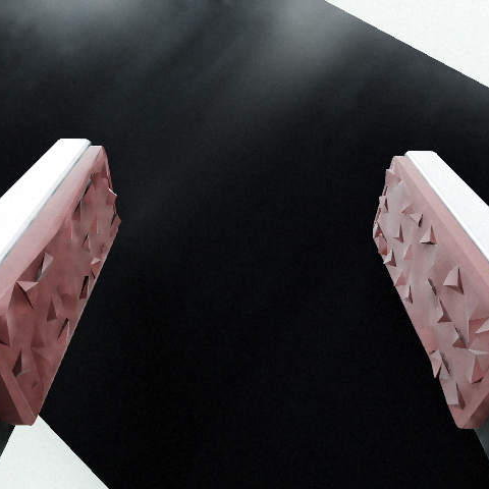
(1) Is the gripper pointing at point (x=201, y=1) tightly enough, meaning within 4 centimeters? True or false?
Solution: true
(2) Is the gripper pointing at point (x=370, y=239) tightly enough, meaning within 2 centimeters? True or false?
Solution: false
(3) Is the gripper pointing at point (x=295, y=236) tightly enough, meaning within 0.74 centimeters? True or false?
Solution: false
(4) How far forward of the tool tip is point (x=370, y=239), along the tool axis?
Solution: 0.6 centimeters
